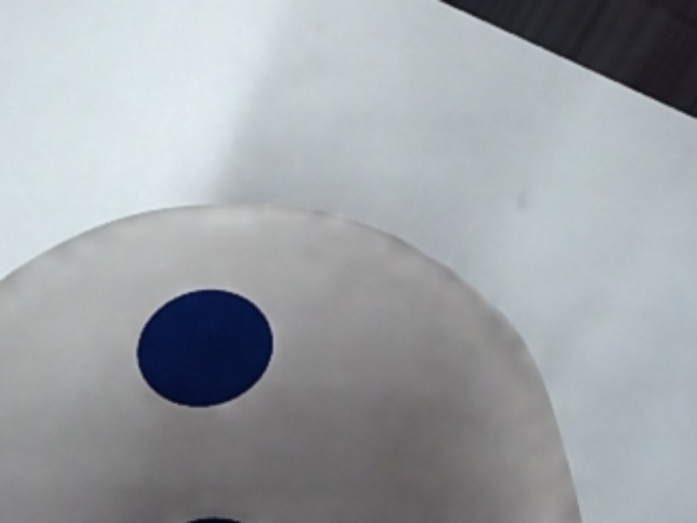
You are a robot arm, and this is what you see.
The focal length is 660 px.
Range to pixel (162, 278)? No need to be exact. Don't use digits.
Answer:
nine centimetres
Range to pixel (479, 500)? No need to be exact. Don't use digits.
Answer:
seven centimetres
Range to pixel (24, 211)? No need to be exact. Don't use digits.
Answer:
nineteen centimetres
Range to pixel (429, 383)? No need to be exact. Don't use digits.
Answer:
eight centimetres
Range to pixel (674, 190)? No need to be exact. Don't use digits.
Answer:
seventeen centimetres
